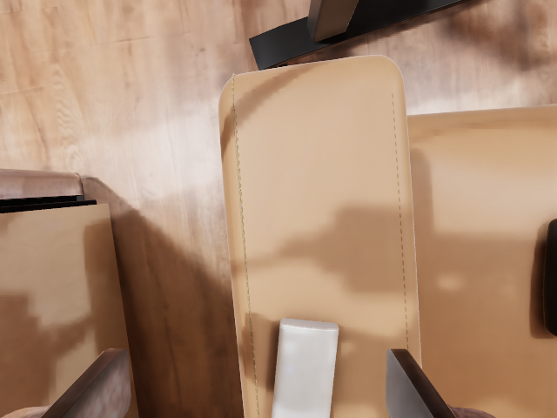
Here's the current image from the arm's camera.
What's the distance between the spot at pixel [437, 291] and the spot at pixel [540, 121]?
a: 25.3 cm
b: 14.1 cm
a
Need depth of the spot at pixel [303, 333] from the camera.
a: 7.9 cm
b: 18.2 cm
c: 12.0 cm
b
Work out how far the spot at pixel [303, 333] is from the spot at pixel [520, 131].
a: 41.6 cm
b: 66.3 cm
a
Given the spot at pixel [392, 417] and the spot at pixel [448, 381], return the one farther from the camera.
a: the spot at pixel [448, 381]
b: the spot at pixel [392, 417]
a
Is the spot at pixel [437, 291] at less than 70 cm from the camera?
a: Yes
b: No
a
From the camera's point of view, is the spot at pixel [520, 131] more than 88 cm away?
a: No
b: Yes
a
